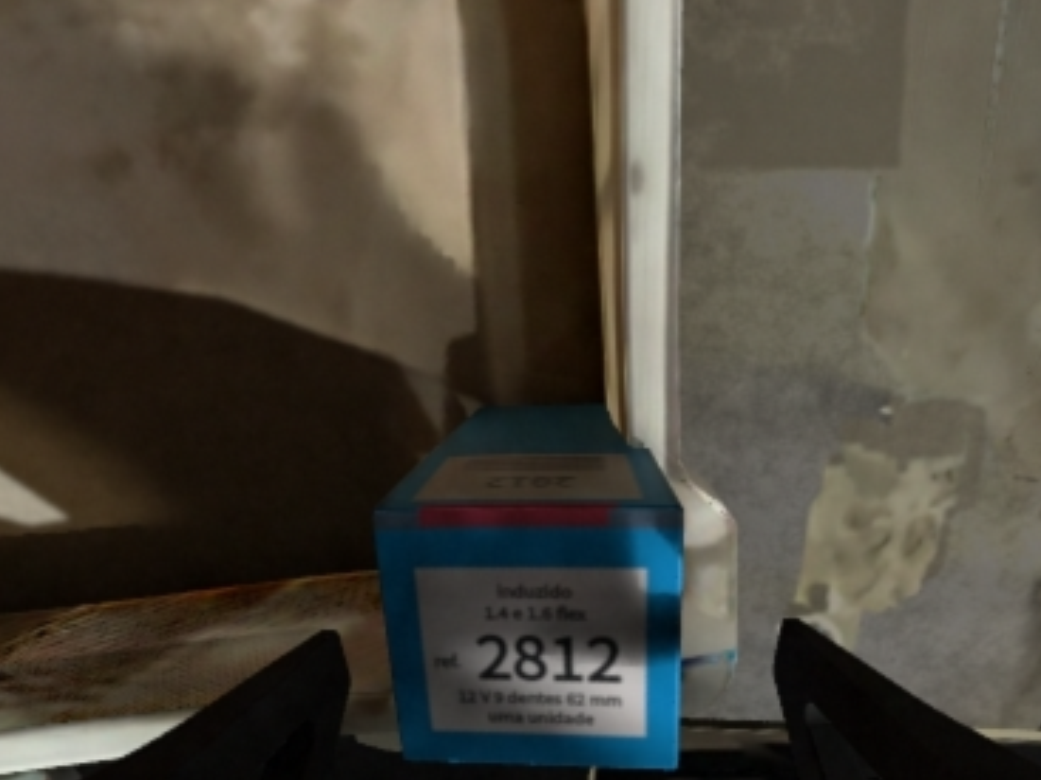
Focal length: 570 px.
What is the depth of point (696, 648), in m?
0.175
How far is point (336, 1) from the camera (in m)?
0.198
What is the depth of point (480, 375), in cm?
23.2
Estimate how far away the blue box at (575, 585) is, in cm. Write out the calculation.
True size ~ 6.2 cm
Edges: (380, 585), (682, 585)
Size in pixels = 682 - 380 = 302 px
Distance = focal length * true size / size in pixels = 570 * 6.2 / 302 = 11.7 cm
